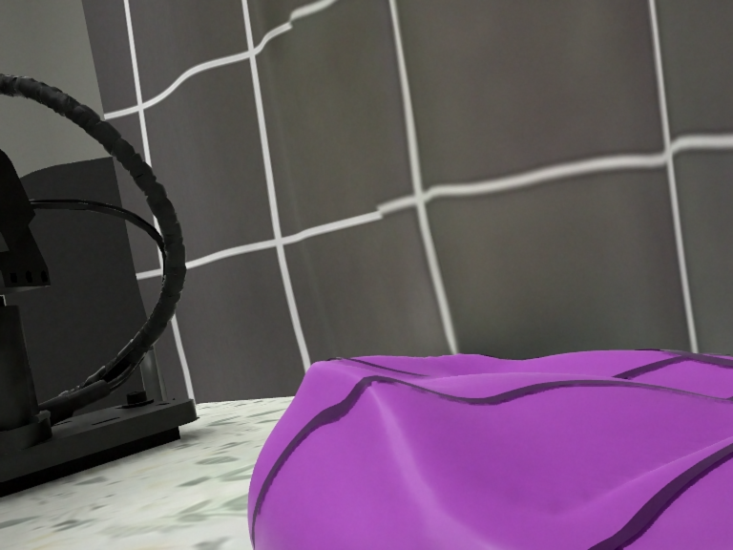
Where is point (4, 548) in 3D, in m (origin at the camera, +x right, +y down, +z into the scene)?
(-0.106, 0.080, 0.244)

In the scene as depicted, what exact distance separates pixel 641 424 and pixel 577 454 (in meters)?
0.012

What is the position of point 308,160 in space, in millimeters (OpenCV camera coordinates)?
(-32, -63, 460)

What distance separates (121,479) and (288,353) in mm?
194

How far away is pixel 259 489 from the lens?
124mm

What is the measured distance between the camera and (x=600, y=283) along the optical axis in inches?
14.98

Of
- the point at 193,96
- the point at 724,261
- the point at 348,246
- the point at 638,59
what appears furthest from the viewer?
the point at 193,96

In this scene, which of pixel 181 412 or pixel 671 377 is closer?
pixel 671 377

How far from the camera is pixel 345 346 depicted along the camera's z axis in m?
0.470

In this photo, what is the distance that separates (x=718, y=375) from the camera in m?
0.135

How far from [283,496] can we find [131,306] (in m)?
1.504

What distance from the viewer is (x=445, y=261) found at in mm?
413

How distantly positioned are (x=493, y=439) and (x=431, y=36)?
1.092ft

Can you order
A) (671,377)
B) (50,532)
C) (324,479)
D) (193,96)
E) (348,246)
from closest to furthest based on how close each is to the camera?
1. (324,479)
2. (671,377)
3. (50,532)
4. (348,246)
5. (193,96)

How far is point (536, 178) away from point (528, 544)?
328 mm

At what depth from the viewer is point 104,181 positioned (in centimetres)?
151.9

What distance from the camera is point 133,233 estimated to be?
0.578m

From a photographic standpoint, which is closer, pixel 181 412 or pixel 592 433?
pixel 592 433

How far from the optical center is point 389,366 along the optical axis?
0.561 ft

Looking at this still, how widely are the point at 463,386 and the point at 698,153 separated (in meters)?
0.252

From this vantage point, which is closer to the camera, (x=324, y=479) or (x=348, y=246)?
(x=324, y=479)

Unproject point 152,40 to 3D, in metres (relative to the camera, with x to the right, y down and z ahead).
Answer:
(-0.142, -0.155, 0.551)

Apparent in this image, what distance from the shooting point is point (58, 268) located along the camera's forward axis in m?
1.517
